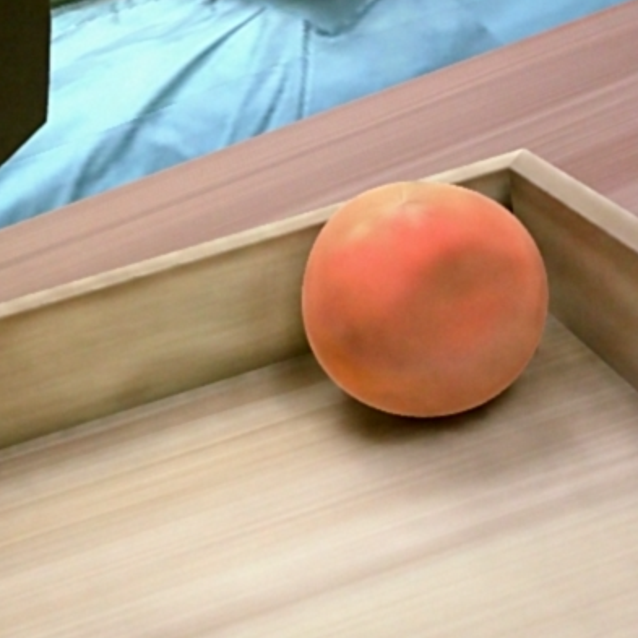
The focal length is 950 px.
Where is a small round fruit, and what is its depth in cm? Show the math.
Pixel: (393, 255)
Opposite edges: (302, 299), (548, 299)
Span in pixels = 548 - 302 = 246 px
Physical span ≈ 5.0 cm
Distance = focal length × physical span / span in pixels = 950 × 5.0 / 246 = 19.3 cm
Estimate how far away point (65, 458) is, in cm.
21.8
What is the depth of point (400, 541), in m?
0.173
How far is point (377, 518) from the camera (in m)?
0.179
